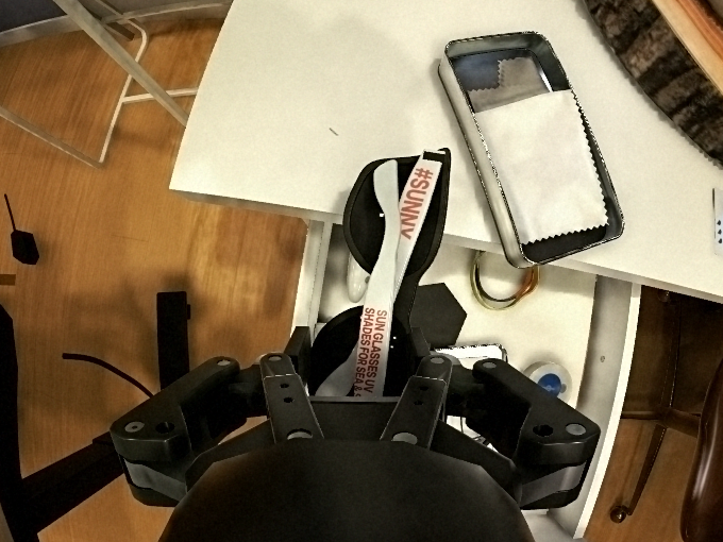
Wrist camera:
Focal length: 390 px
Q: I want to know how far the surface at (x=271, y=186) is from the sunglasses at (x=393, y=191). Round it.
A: 4 inches
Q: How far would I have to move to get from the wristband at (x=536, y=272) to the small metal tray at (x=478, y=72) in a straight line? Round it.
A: 8 inches
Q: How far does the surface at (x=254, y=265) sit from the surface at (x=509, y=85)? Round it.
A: 33 inches
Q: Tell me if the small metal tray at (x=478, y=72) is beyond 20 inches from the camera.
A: no
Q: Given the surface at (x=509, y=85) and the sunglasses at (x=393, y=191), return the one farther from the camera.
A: the surface at (x=509, y=85)
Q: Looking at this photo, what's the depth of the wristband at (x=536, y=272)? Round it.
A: 14 inches
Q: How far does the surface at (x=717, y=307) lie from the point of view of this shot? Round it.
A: 35 inches
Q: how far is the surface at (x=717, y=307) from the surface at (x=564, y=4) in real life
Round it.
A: 47 inches
